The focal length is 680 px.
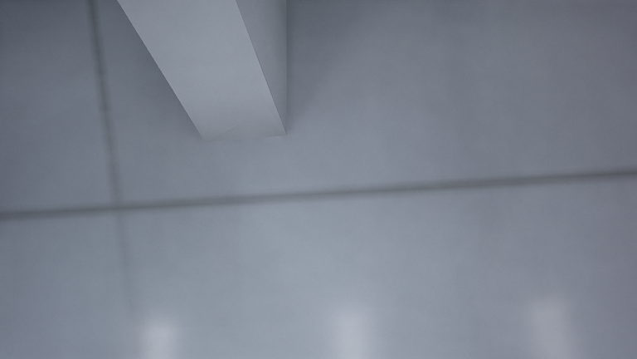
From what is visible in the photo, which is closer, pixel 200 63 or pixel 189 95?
pixel 200 63

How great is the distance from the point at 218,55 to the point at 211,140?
6.98 inches

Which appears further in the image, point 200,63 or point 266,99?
point 266,99

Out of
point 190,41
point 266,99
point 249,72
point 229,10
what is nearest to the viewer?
point 229,10

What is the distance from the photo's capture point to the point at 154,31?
2.036ft

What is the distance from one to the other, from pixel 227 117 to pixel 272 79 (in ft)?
0.233

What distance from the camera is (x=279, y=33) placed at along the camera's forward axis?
0.814m

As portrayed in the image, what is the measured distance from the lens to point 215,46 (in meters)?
0.643

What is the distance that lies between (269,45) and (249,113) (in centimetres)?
7.9

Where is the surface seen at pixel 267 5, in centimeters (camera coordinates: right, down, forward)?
(-5.6, -18.9, 74.2)

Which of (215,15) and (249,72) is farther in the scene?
(249,72)

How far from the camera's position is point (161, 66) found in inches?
26.47

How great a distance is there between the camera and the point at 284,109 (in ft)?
2.649

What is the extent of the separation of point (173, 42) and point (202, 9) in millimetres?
58

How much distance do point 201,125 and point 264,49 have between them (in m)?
0.133

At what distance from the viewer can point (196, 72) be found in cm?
68.3

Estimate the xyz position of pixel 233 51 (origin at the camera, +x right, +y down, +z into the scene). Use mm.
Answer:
(-81, -123, 651)

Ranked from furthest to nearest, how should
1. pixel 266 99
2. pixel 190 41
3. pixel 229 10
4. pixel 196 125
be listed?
pixel 196 125
pixel 266 99
pixel 190 41
pixel 229 10

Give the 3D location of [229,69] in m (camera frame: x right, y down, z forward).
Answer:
(-0.089, -0.110, 0.679)

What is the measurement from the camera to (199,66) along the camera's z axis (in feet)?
2.210

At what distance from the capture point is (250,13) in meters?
0.646

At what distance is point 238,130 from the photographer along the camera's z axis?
0.792 meters

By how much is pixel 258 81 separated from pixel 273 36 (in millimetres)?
89
